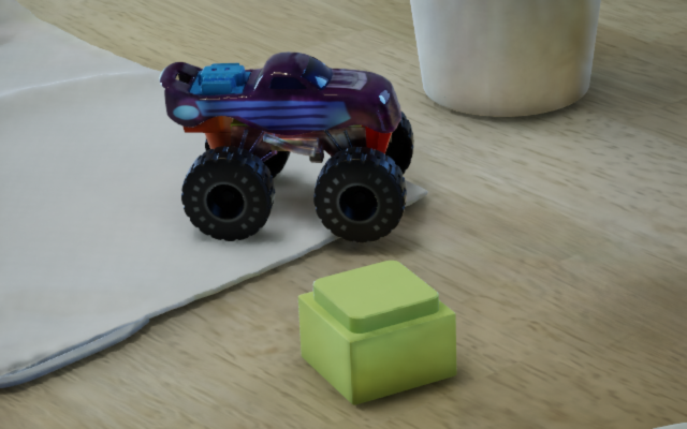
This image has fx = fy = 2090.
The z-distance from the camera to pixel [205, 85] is 63.1 cm.
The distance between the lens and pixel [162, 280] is 60.9 cm.
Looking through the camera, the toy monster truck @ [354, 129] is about 62.9 cm away.
